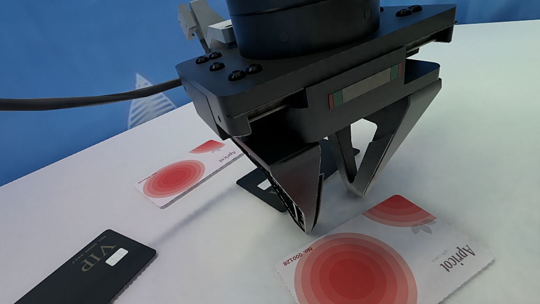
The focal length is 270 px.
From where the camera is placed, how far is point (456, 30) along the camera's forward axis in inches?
18.80

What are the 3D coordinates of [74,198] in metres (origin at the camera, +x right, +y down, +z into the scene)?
(-0.172, 0.041, 0.236)

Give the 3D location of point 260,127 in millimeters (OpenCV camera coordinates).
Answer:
(-4, -9, 104)

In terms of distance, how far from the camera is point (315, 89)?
8.2cm

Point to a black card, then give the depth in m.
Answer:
(106, 257), 0.165 m

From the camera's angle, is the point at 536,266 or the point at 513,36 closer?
the point at 536,266

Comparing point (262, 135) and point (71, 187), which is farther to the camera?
point (71, 187)

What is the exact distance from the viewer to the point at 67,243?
0.613 feet

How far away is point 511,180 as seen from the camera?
15.8 cm

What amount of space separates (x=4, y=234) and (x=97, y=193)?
6.8 centimetres

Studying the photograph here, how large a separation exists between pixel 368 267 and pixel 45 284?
180mm

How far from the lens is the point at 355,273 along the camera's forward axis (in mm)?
125

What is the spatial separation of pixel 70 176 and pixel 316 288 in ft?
0.908

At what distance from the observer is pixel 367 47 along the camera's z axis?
8.8cm

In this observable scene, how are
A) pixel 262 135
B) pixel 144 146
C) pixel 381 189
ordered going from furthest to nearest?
pixel 144 146 > pixel 381 189 > pixel 262 135

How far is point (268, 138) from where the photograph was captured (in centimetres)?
10.2

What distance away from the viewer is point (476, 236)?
13.1 centimetres

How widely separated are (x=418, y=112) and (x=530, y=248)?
0.261ft
